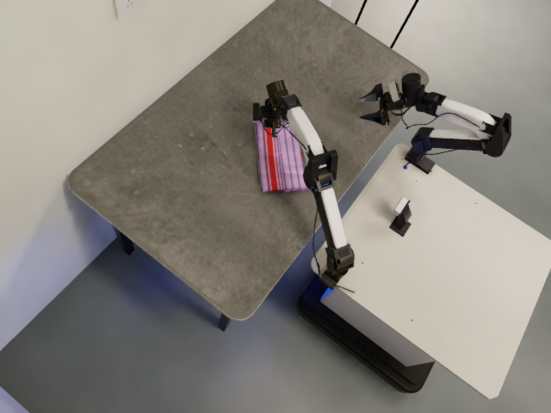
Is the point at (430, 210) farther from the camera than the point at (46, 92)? yes
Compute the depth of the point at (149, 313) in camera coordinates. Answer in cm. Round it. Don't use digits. two hundred four centimetres
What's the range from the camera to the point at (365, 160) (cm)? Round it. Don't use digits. one hundred sixty-nine centimetres
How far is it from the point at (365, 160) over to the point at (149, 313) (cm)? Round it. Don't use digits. one hundred twenty-one centimetres
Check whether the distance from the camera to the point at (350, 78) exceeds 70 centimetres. yes
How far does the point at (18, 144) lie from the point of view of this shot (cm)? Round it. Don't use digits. one hundred eighteen centimetres
